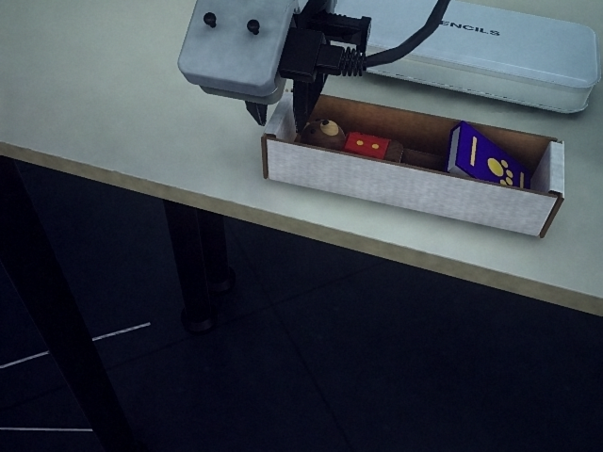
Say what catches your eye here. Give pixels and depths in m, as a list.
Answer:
- cardboard box (484, 204): 0.365 m

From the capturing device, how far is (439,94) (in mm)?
468

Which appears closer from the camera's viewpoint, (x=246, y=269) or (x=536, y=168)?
(x=536, y=168)

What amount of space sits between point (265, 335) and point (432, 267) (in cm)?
89.0

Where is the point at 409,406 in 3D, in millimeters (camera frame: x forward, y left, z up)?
(1137, -199, -333)

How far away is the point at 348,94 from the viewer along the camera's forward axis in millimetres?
465

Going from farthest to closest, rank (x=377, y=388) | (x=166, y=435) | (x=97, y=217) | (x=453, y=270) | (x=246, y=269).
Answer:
(x=97, y=217)
(x=246, y=269)
(x=377, y=388)
(x=166, y=435)
(x=453, y=270)

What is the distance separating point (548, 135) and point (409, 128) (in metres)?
0.112

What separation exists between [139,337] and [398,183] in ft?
3.155

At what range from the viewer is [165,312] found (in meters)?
1.261

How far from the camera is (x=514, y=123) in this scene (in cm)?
44.6

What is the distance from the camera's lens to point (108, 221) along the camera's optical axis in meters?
1.422

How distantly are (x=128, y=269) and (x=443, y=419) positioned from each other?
713mm

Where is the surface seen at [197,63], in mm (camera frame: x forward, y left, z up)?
(269, 45, 71)

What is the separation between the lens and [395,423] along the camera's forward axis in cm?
111.5

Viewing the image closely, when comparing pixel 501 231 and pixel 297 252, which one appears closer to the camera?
pixel 501 231

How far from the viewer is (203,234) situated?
1165mm

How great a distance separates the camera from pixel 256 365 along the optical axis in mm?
1185
